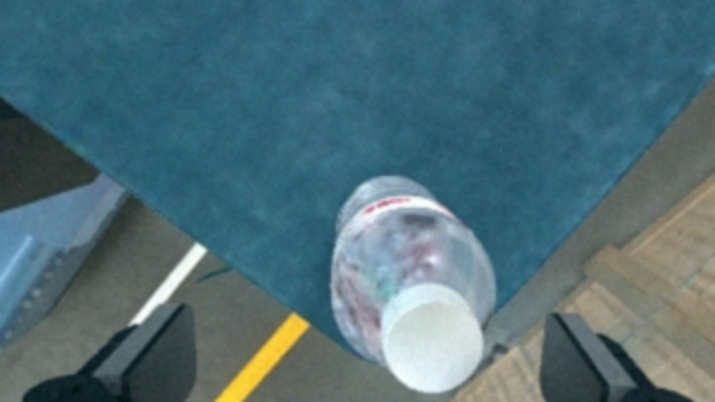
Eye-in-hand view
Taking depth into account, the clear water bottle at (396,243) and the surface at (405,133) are 17 centimetres apart.
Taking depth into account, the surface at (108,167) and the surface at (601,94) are 32 centimetres apart.
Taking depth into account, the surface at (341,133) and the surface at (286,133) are 3 centimetres apart.
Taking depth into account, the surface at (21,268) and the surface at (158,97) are 63 centimetres apart.
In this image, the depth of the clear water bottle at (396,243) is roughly 23 centimetres.
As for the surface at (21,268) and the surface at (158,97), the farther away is the surface at (21,268).
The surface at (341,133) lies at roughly 38 centimetres from the camera.
